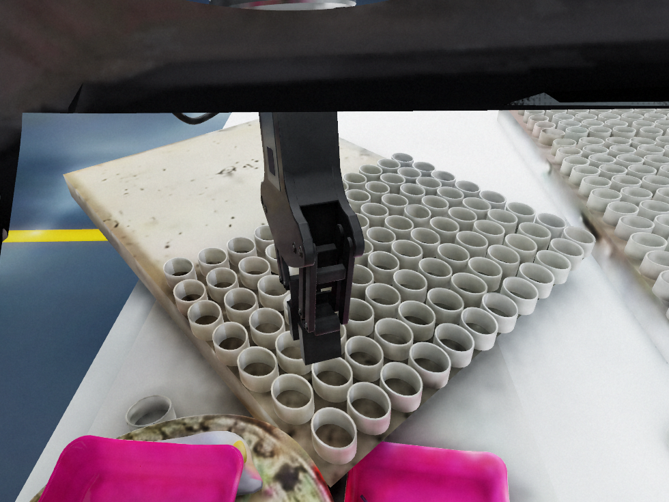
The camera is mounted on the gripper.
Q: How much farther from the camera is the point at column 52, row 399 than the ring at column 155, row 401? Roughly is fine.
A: 38 inches
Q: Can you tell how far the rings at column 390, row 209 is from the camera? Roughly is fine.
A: 21 inches
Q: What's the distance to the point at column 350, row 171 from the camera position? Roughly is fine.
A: 26 inches
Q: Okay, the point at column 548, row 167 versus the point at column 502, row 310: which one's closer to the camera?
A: the point at column 502, row 310
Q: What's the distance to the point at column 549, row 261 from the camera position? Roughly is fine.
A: 19 inches
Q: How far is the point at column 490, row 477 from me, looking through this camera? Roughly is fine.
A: 13 inches
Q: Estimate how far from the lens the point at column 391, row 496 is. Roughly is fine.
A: 13 inches
